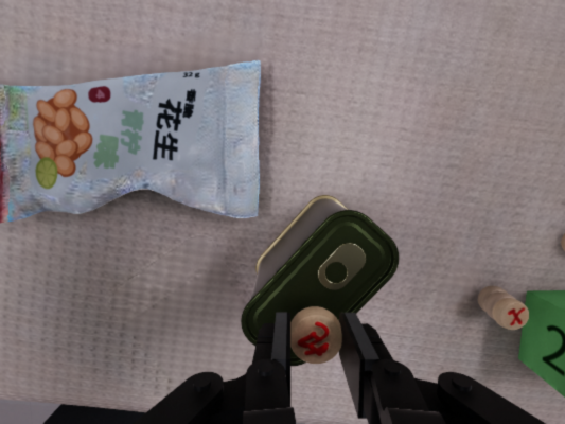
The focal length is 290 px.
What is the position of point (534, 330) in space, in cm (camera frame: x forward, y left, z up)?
(24.3, -21.8, -10.2)

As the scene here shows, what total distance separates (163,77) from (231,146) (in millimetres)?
71

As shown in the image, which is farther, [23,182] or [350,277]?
[23,182]

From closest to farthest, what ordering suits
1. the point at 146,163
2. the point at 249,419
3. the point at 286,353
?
the point at 249,419 < the point at 286,353 < the point at 146,163

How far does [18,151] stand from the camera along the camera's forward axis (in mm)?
211

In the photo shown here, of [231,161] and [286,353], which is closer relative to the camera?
[286,353]

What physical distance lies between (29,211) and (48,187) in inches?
1.03

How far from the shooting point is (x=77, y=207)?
0.202 metres

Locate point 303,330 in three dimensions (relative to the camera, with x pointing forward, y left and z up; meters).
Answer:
(0.127, -0.010, -0.052)

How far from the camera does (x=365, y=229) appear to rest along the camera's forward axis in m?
0.155

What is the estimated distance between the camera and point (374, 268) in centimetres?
15.8

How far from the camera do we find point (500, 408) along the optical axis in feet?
0.243

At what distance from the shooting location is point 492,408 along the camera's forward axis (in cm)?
7.4

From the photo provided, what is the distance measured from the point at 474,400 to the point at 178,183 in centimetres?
18.5

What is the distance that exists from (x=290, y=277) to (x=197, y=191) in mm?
91

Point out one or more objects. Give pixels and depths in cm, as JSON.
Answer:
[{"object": "white snack bag", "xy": [100, 140], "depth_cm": 20.7}]

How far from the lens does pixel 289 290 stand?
0.525 ft

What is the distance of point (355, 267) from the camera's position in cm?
15.6
